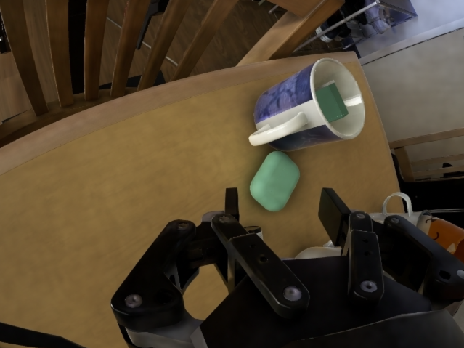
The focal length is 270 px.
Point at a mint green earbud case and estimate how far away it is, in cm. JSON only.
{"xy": [271, 174], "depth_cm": 26.2}
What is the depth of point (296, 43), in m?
0.316
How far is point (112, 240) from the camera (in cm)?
20.4
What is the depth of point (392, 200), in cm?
43.0
